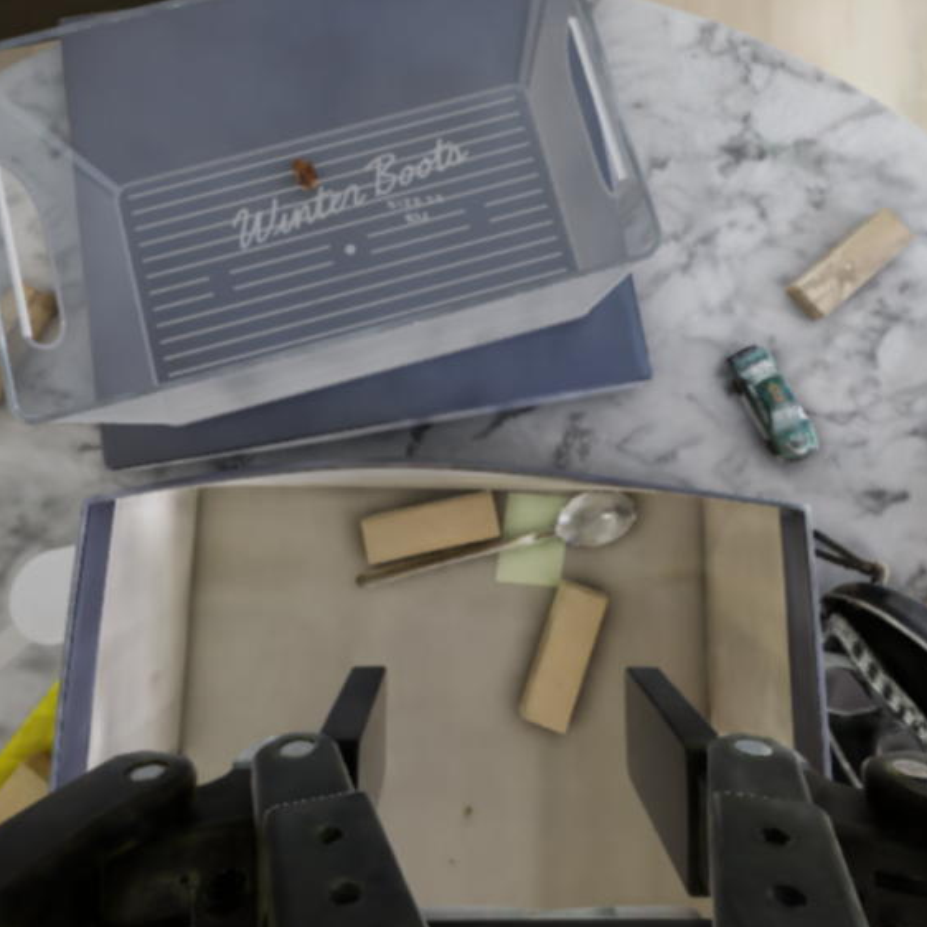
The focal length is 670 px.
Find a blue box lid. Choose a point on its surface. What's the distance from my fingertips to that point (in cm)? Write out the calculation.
Where the fingertips would meet: pixel (503, 712), depth ≈ 13.8 cm
Blue box lid: pixel (553, 365), depth ≈ 37.4 cm
Ahead = object depth - fingertip depth = 37.4 - 13.8 = 23.6 cm
Right of the fingertips ≈ 4.3 cm
Down from the fingertips ≈ -7.2 cm
Straight-line distance = sqrt(ahead^2 + right^2 + down^2) = sqrt(23.6^2 + 4.3^2 + (-7.2)^2) = 25.0 cm
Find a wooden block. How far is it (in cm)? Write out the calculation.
Location: (551, 660)
Opposite edges: (540, 723), (585, 587)
Size in the image = sqrt((585 - 540)^2 + (723 - 587)^2) = 143 px
True size ≈ 7.6 cm
Depth = focal length * true size / size in the image = 670 * 7.6 / 143 = 35.6 cm
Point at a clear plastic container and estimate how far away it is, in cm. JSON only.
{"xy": [442, 84], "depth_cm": 37.1}
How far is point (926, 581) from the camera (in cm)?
38.9
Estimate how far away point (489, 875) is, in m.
0.366
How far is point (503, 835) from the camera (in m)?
0.369
